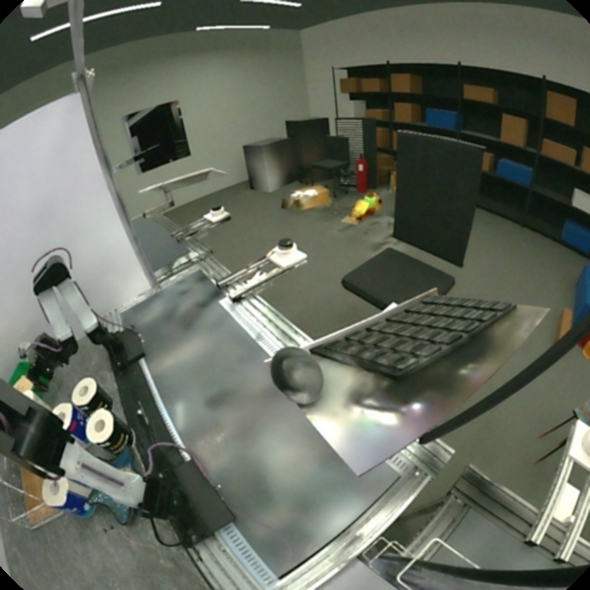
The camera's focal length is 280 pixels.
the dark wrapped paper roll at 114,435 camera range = 52.2 centimetres
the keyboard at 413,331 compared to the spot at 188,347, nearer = the keyboard at 413,331
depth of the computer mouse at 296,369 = 30.0 centimetres
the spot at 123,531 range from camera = 39.5 centimetres
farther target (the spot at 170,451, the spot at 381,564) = the spot at 170,451
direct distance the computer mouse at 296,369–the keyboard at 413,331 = 15.3 centimetres
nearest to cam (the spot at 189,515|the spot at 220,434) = the spot at 189,515
